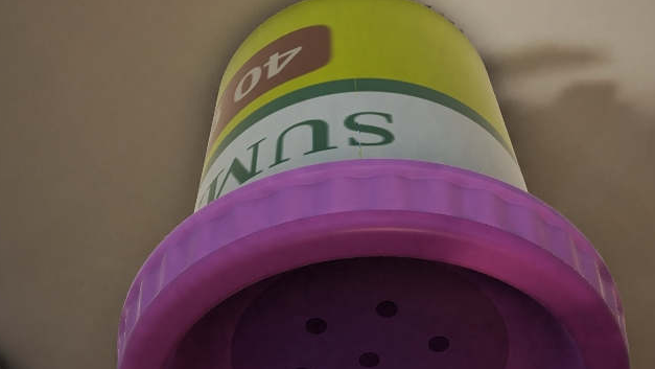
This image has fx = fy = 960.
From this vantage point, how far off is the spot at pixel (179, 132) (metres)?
Around 0.141 m.
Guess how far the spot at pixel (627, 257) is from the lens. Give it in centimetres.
Around 15.7 cm.
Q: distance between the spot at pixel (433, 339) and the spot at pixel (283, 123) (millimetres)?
Around 28 mm.
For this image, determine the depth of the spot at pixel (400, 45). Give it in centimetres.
Around 11.5 cm.
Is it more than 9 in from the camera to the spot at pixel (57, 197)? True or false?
False.
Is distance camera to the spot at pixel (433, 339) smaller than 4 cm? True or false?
False.
